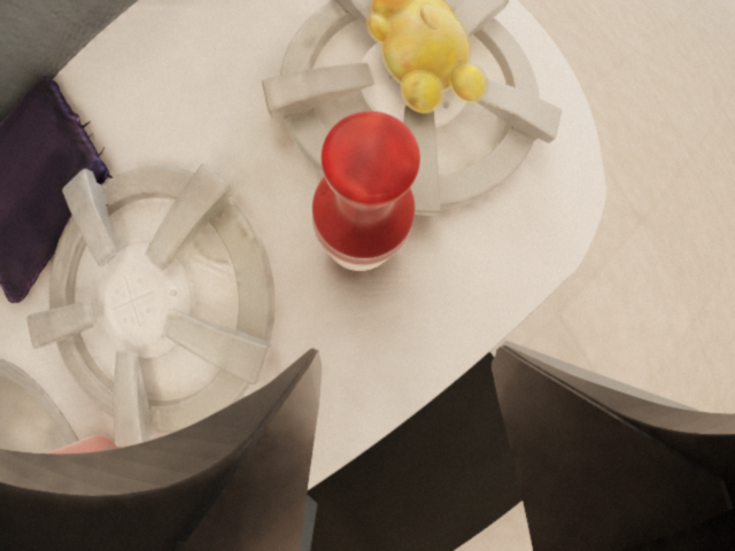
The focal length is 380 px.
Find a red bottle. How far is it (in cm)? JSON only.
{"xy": [374, 222], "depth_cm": 9.0}
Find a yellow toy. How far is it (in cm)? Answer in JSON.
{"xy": [436, 62], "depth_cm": 13.2}
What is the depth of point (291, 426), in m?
0.076
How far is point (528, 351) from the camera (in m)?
0.570
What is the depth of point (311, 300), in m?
0.170
